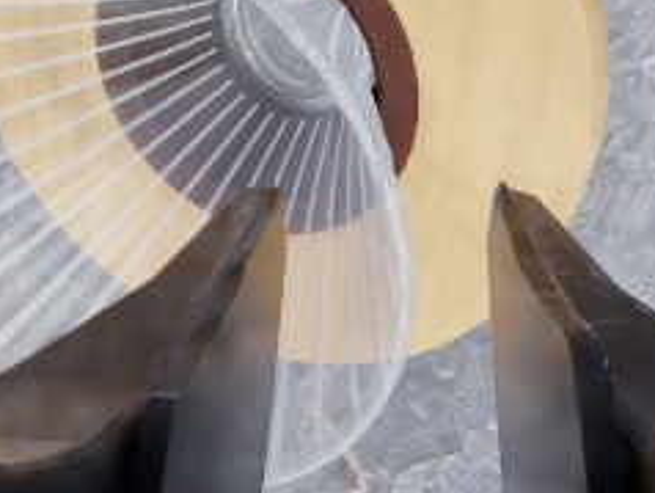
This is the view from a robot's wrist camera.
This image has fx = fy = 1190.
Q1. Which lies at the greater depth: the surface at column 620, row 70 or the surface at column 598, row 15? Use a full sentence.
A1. Comparing the surface at column 598, row 15 and the surface at column 620, row 70, the more distant object is the surface at column 620, row 70.

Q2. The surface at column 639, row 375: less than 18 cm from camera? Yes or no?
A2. yes

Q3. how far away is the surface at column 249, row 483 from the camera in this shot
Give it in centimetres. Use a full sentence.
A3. From the viewpoint of this photo, the surface at column 249, row 483 is 12.7 cm away.

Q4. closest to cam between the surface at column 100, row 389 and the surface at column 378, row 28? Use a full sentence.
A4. Comparing the surface at column 100, row 389 and the surface at column 378, row 28, the smaller distance from the camera belongs to the surface at column 100, row 389.

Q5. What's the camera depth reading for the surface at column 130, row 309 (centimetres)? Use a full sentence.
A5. Looking through the camera, the surface at column 130, row 309 is about 10.3 cm away.

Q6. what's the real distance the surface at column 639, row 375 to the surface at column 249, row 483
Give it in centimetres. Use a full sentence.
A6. The straight-line distance between the surface at column 639, row 375 and the surface at column 249, row 483 is 5.3 cm.

